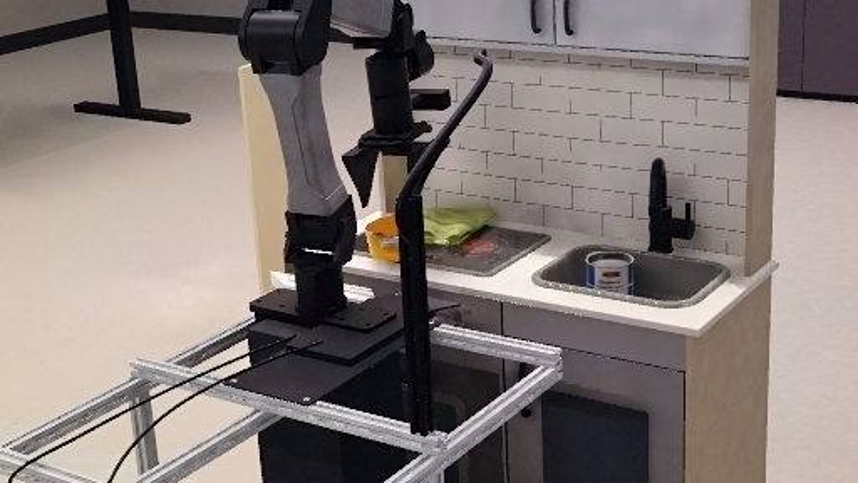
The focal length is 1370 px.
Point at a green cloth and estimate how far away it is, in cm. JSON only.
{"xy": [446, 222], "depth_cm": 211.9}
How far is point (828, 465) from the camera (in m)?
2.751
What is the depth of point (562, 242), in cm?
204.1
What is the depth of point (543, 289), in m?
1.860
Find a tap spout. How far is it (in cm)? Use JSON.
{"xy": [657, 183], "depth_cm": 185.8}
